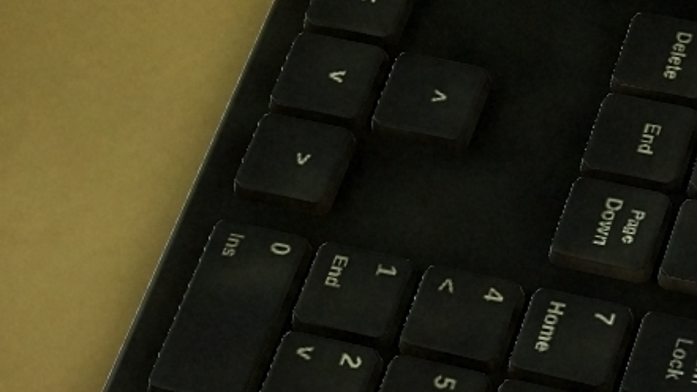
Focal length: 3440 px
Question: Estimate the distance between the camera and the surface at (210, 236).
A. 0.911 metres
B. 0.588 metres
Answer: B.

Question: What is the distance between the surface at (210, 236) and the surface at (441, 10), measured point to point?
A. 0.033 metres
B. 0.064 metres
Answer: B.

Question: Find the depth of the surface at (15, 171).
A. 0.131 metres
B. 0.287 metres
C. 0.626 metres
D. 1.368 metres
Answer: C.

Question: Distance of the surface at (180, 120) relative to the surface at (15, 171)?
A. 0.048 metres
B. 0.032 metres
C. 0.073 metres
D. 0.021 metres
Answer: B.

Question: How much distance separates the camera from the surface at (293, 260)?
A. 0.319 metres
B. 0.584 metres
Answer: B.

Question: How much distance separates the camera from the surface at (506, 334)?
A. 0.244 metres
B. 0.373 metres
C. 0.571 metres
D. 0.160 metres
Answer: C.

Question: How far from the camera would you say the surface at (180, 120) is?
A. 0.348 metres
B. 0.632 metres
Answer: B.

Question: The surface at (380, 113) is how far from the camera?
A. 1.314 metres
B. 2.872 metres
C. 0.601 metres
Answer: C.

